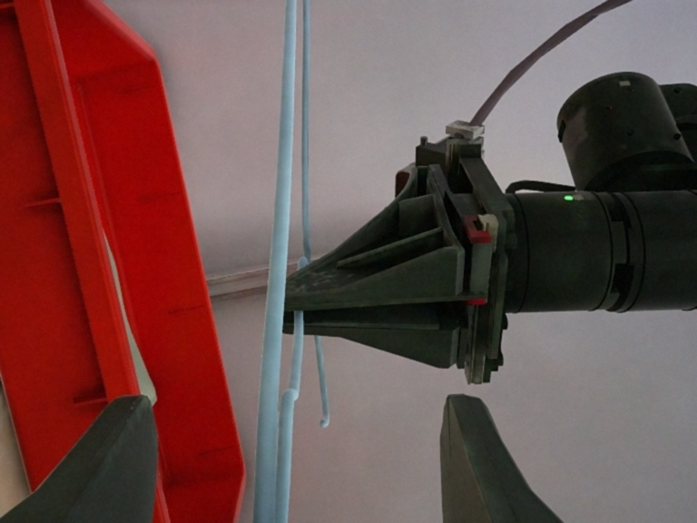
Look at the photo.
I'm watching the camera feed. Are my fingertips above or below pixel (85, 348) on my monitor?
In the camera image, the fingertips are below pixel (85, 348).
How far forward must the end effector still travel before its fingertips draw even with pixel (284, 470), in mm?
29 millimeters.
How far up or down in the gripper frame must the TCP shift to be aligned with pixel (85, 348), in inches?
Move 4 inches down.
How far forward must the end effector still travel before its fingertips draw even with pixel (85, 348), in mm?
234 millimeters.
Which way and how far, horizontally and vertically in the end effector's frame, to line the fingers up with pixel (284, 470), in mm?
It's 7 millimeters left and 24 millimeters down.
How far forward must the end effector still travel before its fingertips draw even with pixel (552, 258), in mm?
165 millimeters.
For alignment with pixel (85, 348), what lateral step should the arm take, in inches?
From here, 6 inches left.
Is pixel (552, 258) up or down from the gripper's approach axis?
Shift down.
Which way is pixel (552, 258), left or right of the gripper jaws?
Should be right.
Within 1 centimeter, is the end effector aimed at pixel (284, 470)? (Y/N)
N
